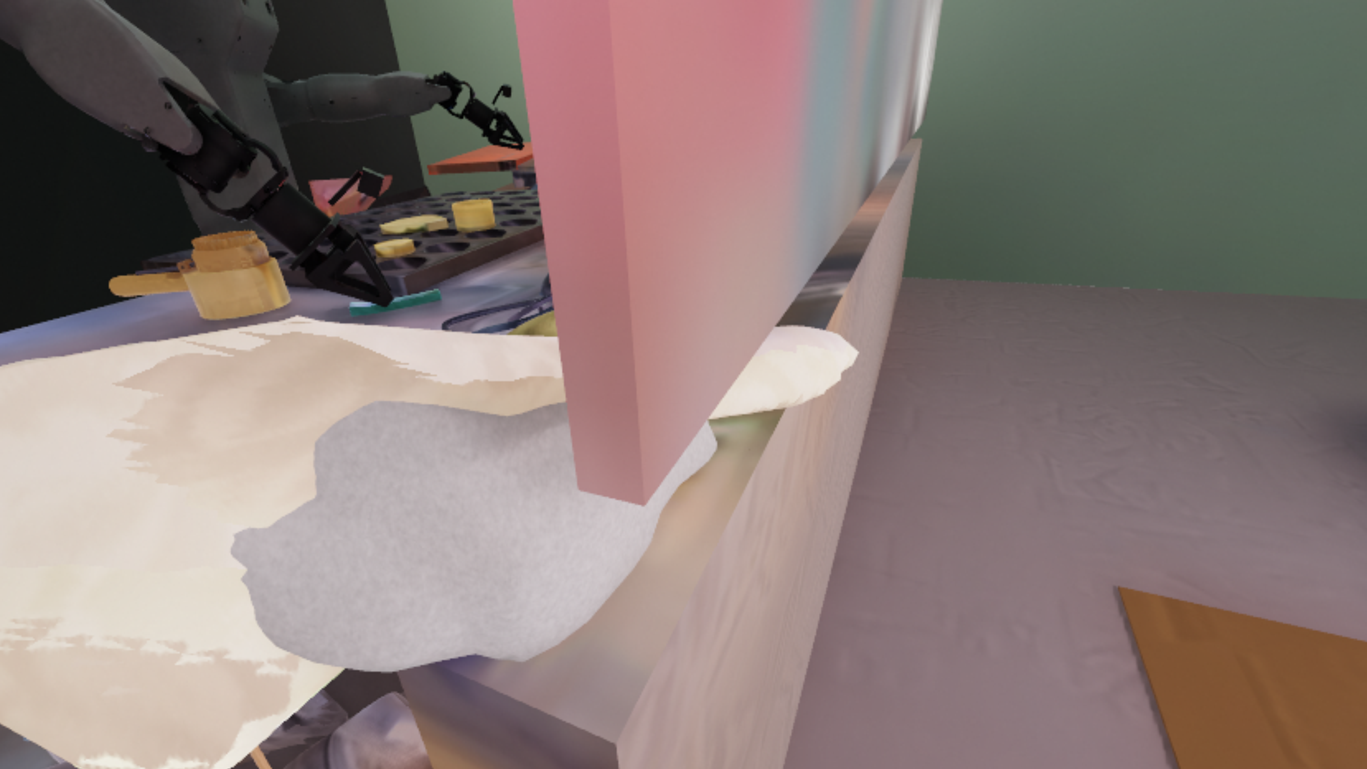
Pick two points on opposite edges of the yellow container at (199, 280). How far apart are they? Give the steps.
Actual span: about 20.8 cm
Edge pixels: (123, 296), (278, 265)
Apparent span = sqrt((278 - 123)^2 + (296 - 265)^2) = 158 px
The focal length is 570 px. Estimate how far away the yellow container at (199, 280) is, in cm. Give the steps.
Distance from the camera = focal length * actual span / apparent span = 570 * 20.8 / 158 = 75.0 cm
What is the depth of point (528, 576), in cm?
25.2
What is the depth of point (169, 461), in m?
0.216
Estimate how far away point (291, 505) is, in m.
0.232
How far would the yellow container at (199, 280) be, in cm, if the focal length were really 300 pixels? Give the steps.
Distance from the camera = focal length * actual span / apparent span = 300 * 20.8 / 158 = 39.5 cm
